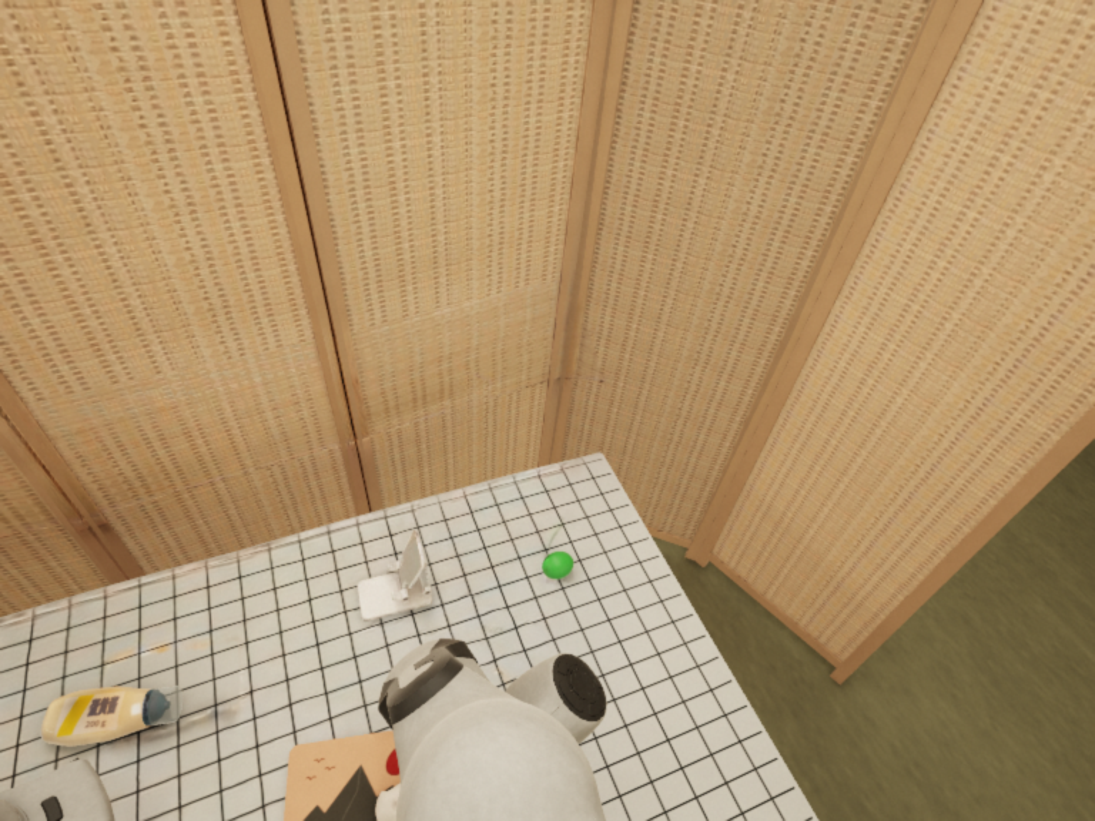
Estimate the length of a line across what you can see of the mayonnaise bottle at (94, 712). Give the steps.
True size ≈ 7.1 cm
Edges: (91, 688), (98, 742)
Size in the image = sqrt((98 - 91)^2 + (742 - 688)^2) = 54 px
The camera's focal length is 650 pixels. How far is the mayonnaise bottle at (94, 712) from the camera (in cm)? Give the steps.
Distance from the camera = focal length * true size / size in the image = 650 * 7.1 / 54 = 85.5 cm
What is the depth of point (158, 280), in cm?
97.9
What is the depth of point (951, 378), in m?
1.154
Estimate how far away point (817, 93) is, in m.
1.046
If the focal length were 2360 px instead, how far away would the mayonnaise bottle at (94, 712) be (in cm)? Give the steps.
Distance from the camera = focal length * true size / size in the image = 2360 * 7.1 / 54 = 310.3 cm
